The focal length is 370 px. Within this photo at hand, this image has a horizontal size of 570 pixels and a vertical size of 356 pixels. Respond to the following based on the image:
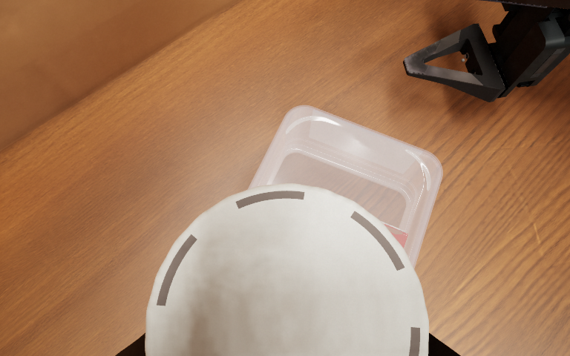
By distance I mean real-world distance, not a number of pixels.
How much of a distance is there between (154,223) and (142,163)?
61 mm

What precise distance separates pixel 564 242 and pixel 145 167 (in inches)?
15.28

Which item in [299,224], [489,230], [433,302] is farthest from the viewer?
[489,230]

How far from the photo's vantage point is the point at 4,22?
273 mm

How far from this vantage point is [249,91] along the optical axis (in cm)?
37.7

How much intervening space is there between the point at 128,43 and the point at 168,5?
0.176 ft

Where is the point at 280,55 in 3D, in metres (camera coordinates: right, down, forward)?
(-0.005, -0.132, 0.394)

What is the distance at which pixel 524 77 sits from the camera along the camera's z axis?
0.932 ft

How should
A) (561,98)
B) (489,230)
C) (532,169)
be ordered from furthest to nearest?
(561,98) → (532,169) → (489,230)

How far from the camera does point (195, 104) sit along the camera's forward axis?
370 millimetres

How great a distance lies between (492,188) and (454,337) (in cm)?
14.0

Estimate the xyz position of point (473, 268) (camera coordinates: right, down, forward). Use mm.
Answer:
(164, 78, 318)

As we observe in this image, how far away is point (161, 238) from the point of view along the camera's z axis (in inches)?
12.68

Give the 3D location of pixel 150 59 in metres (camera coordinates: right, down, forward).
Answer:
(-0.143, -0.126, 0.388)

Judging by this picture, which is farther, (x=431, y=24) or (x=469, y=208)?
(x=431, y=24)

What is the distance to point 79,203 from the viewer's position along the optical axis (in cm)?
33.2

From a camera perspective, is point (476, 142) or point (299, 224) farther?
point (476, 142)

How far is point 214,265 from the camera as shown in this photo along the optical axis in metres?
0.046

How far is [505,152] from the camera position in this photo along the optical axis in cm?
35.8

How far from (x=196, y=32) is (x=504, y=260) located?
380 mm

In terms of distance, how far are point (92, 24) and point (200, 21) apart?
117 millimetres

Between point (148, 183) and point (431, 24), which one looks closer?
point (148, 183)

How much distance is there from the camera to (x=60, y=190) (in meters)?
0.336
